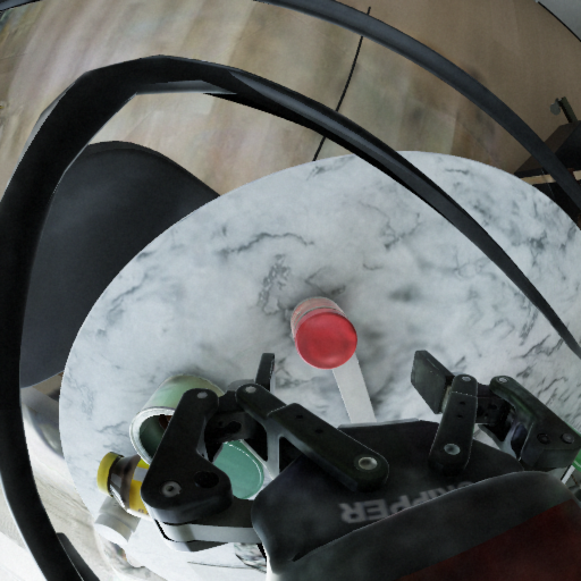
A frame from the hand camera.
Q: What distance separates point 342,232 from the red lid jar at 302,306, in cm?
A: 7.1
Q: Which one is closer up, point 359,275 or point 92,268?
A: point 359,275
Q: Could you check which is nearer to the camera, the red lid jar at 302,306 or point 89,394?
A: red lid jar at 302,306
